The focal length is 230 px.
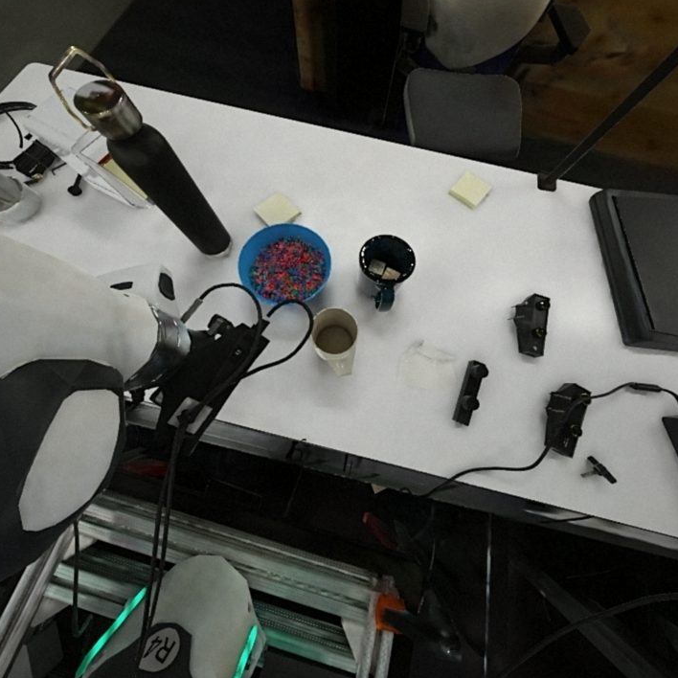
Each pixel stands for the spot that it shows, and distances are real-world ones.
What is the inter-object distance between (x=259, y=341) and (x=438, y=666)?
5.184 ft

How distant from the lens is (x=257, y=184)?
0.546m

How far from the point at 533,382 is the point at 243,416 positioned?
0.571 m

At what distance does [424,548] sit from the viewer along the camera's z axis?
107.2 cm

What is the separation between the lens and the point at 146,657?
0.741 feet

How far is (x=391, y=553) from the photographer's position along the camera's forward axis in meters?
0.390

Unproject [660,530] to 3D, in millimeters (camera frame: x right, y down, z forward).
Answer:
(564, 332, 411)

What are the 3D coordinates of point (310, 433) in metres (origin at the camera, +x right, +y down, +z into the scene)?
(-0.050, 0.170, 0.432)

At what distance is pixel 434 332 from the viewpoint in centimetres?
47.7

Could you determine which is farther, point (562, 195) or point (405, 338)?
point (562, 195)

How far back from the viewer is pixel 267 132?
583 mm

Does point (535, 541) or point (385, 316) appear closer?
point (385, 316)

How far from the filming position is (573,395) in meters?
0.435

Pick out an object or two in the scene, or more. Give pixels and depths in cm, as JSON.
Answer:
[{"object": "black cable", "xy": [638, 387], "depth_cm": 44.9}, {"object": "beige mug", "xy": [339, 346], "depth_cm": 46.2}, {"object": "plastic box", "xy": [52, 132], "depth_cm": 39.5}, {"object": "black water bottle", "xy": [175, 190], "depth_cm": 33.6}]

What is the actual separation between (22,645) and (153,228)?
675 millimetres

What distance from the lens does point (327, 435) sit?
0.432 m

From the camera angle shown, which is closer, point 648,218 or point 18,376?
point 18,376

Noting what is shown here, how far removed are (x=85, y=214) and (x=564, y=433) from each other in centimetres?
109.0
